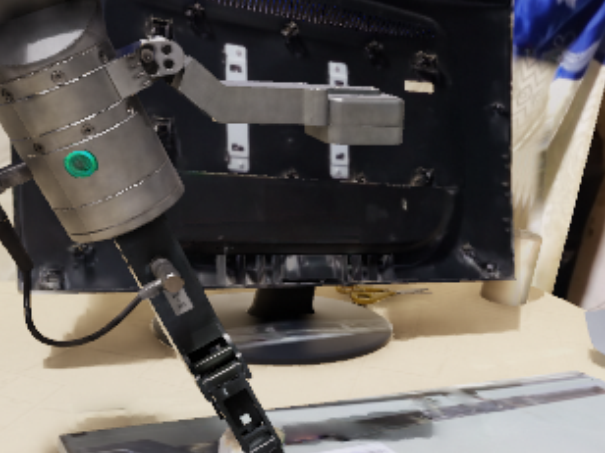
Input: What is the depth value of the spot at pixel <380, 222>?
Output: The spot at pixel <380, 222> sits 71.5 centimeters from the camera.
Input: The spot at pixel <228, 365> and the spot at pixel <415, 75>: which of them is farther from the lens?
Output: Between the spot at pixel <228, 365> and the spot at pixel <415, 75>, the greater distance from the camera belongs to the spot at pixel <415, 75>.
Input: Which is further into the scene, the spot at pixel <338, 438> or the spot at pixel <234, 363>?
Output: Given the spot at pixel <338, 438> and the spot at pixel <234, 363>, the farther one from the lens is the spot at pixel <338, 438>.
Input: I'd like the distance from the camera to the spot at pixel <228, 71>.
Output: The camera sees the spot at pixel <228, 71> at a depth of 70.0 centimeters.
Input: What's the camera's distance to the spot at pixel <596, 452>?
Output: Seen from the camera, the spot at pixel <596, 452> lies at a depth of 48.6 centimeters.
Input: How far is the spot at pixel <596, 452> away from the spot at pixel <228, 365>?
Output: The straight-line distance between the spot at pixel <596, 452> and the spot at pixel <228, 365> is 27.8 centimeters.
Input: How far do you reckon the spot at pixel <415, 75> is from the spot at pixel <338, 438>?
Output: Taking depth into account, the spot at pixel <415, 75> and the spot at pixel <338, 438> are 42.6 centimeters apart.
